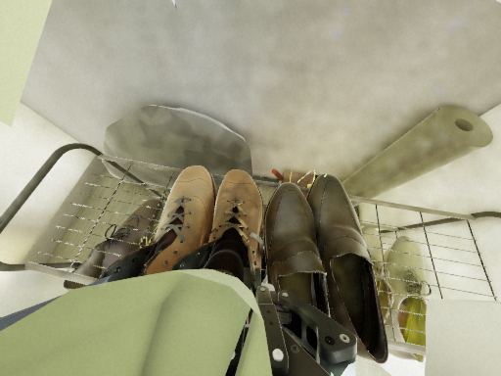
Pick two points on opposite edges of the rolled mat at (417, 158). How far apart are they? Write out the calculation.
True size ≈ 12.8 cm
Endpoints: (406, 133), (424, 174)
Size in pixels = √((424 - 406)² + (174 - 133)²) = 45 px
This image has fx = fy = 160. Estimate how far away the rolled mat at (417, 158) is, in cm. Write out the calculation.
Distance from the camera = focal length × true size / size in pixels = 160 × 12.8 / 45 = 45.5 cm
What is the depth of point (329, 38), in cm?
31.6
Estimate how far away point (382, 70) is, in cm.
35.1
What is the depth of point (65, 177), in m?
0.802
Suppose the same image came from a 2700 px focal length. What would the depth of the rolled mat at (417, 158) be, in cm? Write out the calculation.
Distance from the camera = focal length × true size / size in pixels = 2700 × 12.8 / 45 = 768.0 cm
